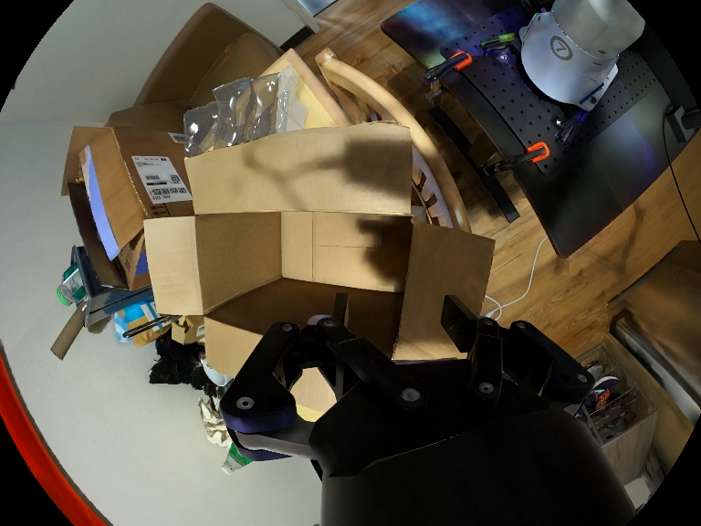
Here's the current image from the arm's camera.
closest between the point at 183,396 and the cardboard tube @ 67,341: the cardboard tube @ 67,341
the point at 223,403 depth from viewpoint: 6.4 cm
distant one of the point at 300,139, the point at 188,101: the point at 188,101
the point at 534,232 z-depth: 102.8 cm
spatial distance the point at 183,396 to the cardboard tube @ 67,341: 46.4 cm
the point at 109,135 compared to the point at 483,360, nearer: the point at 483,360
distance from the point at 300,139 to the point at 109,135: 52.7 cm
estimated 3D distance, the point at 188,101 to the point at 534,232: 182.7 cm
